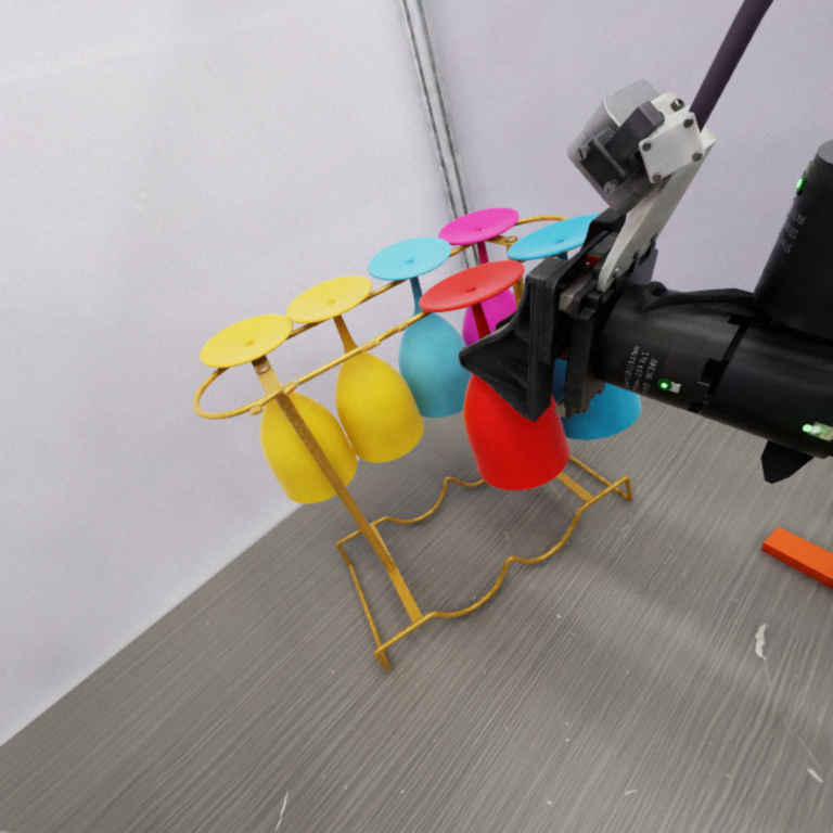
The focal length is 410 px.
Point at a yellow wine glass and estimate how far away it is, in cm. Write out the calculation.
Position in the image: (373, 435)
Opposite edges: (340, 422), (411, 391)
Apparent size = sqrt((411 - 340)^2 + (422 - 391)^2) = 77 px
Physical size: about 7.7 cm
Depth = focal length * physical size / apparent size = 410 * 7.7 / 77 = 41.0 cm
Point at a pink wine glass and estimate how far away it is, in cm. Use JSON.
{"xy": [472, 227], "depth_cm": 39.1}
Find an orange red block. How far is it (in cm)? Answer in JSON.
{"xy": [819, 562], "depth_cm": 37.4}
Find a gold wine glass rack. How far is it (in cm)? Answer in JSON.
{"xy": [263, 371], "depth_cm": 29.1}
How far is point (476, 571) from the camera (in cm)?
48.8
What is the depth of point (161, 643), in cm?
55.0
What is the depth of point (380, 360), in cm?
39.0
